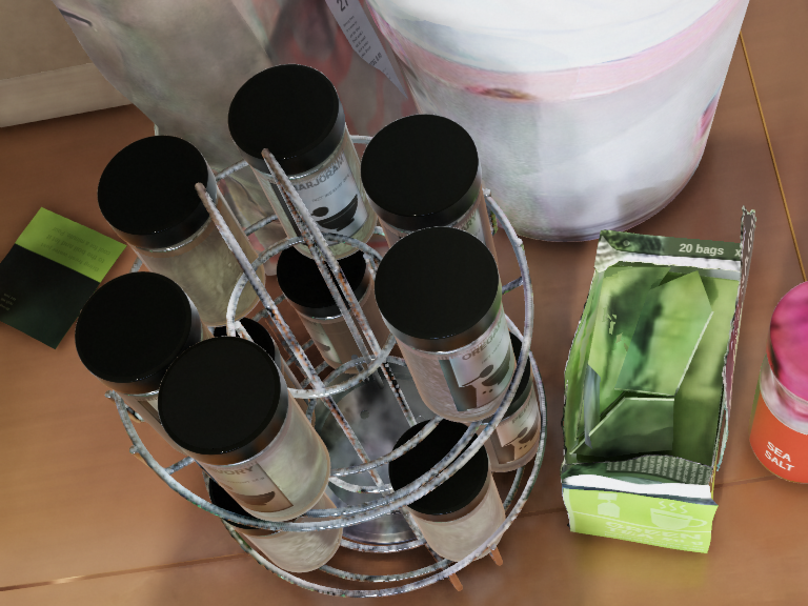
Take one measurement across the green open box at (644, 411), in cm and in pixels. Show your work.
Actual size ≈ 14.9 cm
Endpoints: (628, 540), (668, 236)
Size in pixels = √((668 - 628)² + (540 - 236)²) = 307 px
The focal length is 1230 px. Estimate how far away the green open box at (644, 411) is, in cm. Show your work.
Depth = focal length · actual size / size in pixels = 1230 · 14.9 / 307 = 59.7 cm
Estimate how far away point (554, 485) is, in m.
0.640
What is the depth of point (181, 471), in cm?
67.8
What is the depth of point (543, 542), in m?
0.628
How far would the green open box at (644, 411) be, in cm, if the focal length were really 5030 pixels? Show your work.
Depth = focal length · actual size / size in pixels = 5030 · 14.9 / 307 = 244.1 cm
